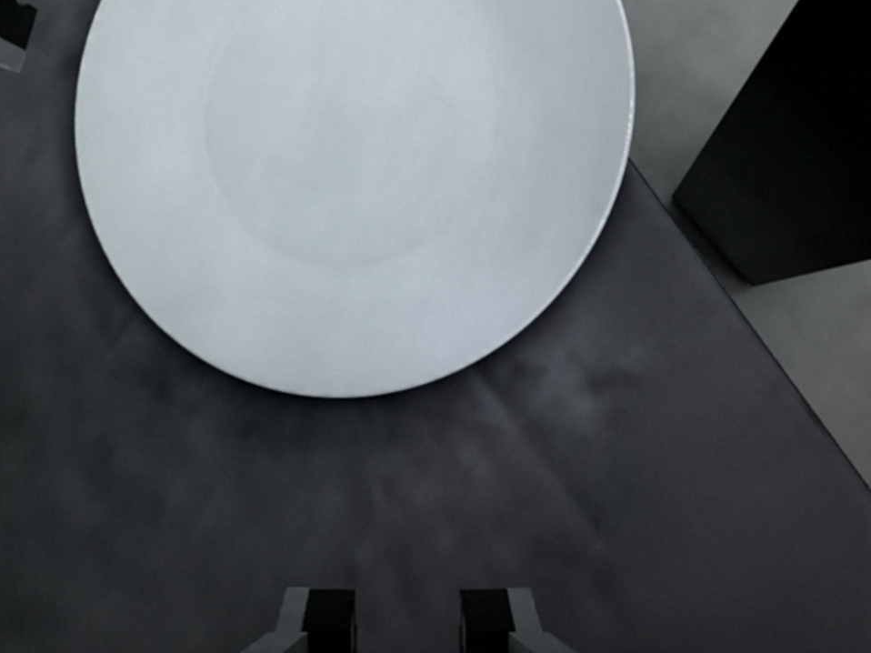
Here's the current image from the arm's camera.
**Question:** Determine the lateral and vertical displacement of the end effector required to align it with the point at <48, 196> in the gripper frame.
1) 5 inches left, 3 inches up 2) 5 inches right, 3 inches down 3) 5 inches right, 3 inches up 4) 5 inches left, 3 inches down
**Answer:** 1

**Question:** Please say distance from gripper finger tip until the point at <384, 525>.
1) 2 inches 2) 3 inches 3) 1 inch
**Answer:** 2

**Question:** pointing at the point at <314, 157>: required horizontal and vertical move
1) 1 inch right, 4 inches down 2) 1 inch right, 4 inches up 3) 1 inch left, 4 inches down 4) 1 inch left, 4 inches up
**Answer:** 4

